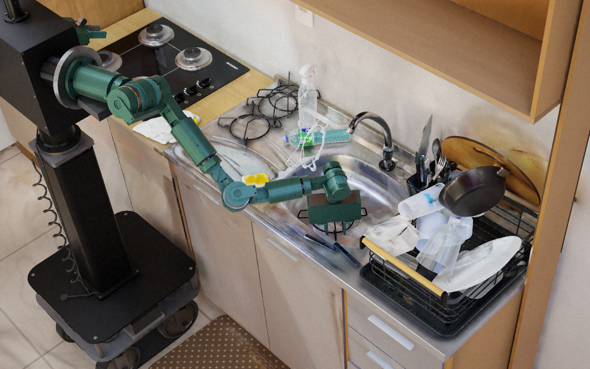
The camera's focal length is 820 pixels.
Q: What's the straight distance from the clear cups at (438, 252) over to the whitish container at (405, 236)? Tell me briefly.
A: About 0.09 m apart.
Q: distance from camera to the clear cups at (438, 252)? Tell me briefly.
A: Estimated at 2.12 m.
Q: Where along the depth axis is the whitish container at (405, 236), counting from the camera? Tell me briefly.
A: Maybe 2.13 m.
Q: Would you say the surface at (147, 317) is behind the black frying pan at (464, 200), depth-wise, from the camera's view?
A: yep
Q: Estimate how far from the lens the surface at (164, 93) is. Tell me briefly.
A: About 2.08 m from the camera.
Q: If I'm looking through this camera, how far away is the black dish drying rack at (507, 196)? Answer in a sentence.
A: It's roughly 2.24 m from the lens.
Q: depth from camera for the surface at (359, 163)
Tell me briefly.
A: Depth: 2.61 m.
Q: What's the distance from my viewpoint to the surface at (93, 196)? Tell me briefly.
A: Estimated at 2.61 m.
